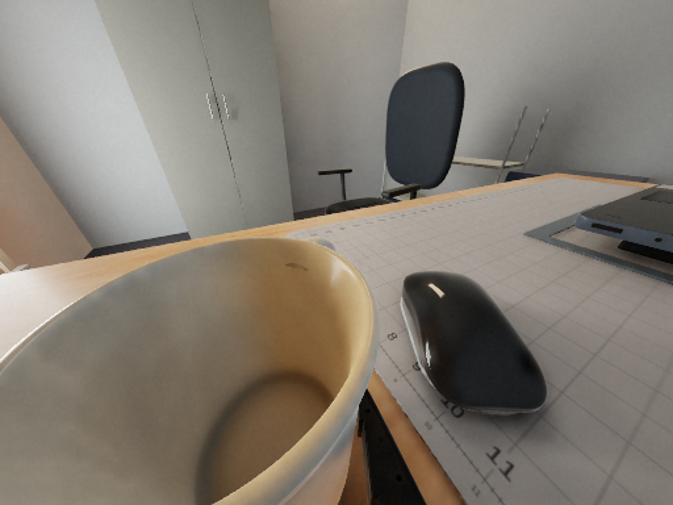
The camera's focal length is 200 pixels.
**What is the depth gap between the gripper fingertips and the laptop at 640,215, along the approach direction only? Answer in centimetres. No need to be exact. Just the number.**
19

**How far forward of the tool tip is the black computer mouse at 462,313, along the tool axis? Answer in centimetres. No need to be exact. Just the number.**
4

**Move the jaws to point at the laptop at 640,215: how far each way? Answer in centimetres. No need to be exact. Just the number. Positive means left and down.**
[-39, -3]

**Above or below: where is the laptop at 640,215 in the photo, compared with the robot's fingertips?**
above

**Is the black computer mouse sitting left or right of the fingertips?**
right

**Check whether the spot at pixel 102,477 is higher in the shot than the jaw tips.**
no

